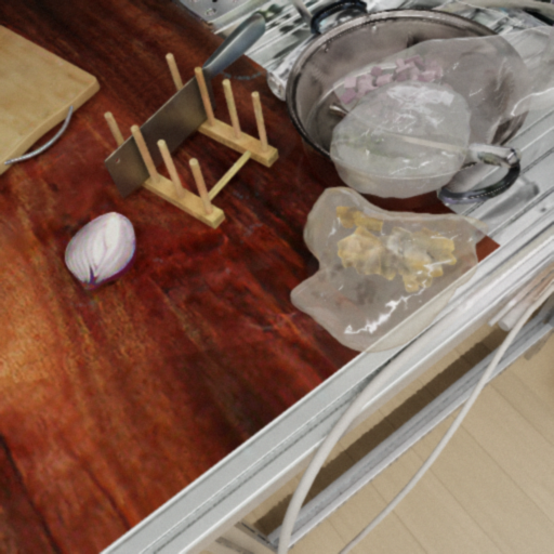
* **measured depth of the wooden rack at (207, 210):** 670 millimetres
* **closer one (the plastic bag at (381, 284), the purple onion at (101, 246)):** the plastic bag
* **farther from camera (the point at (508, 374) vs the point at (511, 219)):** the point at (508, 374)
* **front-most of the point at (541, 143), the point at (182, 371):** the point at (182, 371)
* **viewer distance to the point at (284, 303):** 626 millimetres
